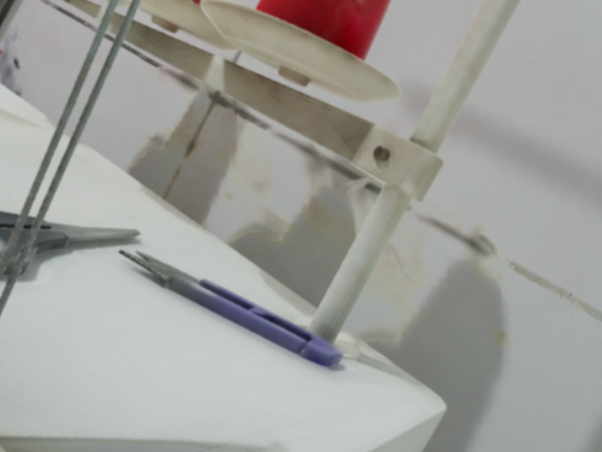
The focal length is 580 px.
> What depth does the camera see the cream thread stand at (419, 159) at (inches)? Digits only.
11.2
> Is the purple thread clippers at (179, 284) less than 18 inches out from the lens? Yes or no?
Yes
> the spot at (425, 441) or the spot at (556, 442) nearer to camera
spot at (425, 441)
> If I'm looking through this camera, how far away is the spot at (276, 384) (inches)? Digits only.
9.1
